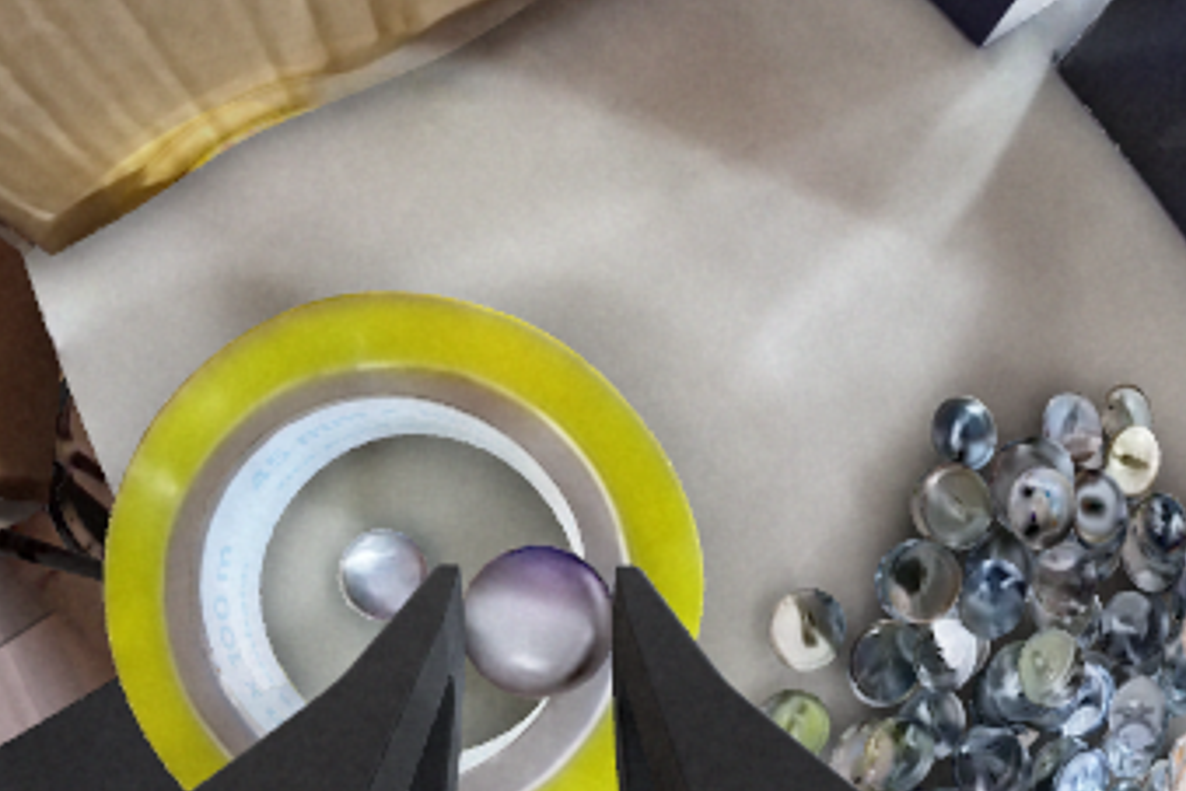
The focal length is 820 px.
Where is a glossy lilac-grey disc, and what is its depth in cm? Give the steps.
Position in the image: (530, 642)
Opposite edges: (537, 546), (537, 699)
Size in pixels = 699 - 546 = 153 px
Actual size ~ 2.1 cm
Depth = focal length * actual size / size in pixels = 820 * 2.1 / 153 = 11.3 cm
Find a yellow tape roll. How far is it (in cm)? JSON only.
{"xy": [288, 428], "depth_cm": 16.1}
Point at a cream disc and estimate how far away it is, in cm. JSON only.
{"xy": [1124, 449], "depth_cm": 19.2}
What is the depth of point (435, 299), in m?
0.165
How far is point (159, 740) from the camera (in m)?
0.139
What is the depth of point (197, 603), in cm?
14.8
